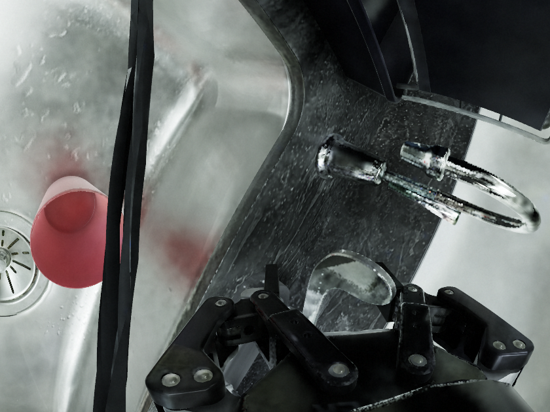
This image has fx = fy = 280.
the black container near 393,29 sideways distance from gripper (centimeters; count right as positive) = +8.1
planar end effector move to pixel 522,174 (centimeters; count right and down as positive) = (+22.6, -7.7)
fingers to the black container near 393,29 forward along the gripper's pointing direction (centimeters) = 8.4
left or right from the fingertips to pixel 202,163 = left
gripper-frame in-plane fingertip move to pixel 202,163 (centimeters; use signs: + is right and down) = (-9.4, -6.8)
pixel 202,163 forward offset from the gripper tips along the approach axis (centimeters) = 8.3
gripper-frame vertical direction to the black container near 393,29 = up
